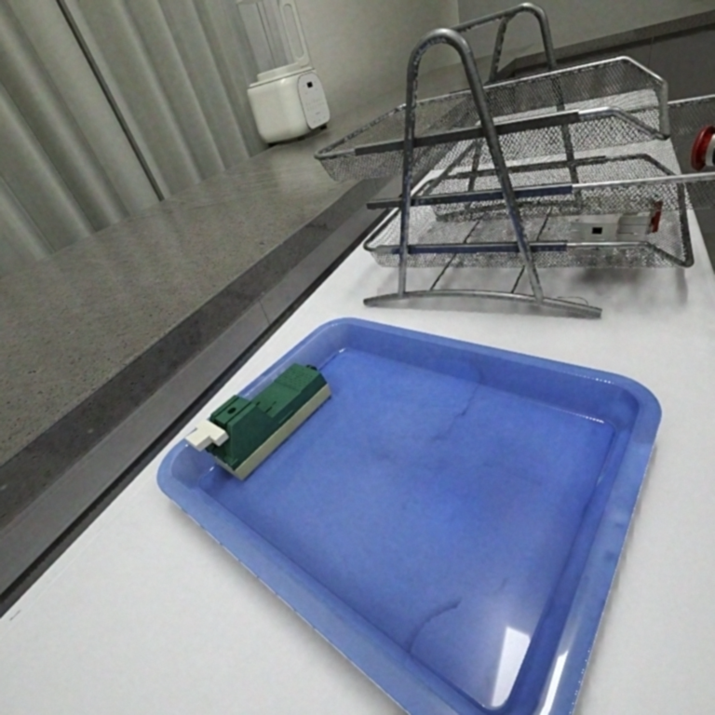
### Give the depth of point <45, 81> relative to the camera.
About 31.2 inches

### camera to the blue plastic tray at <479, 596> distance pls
About 9.1 inches

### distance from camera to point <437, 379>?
About 15.2 inches

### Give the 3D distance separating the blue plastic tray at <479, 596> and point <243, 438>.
About 8.0 inches

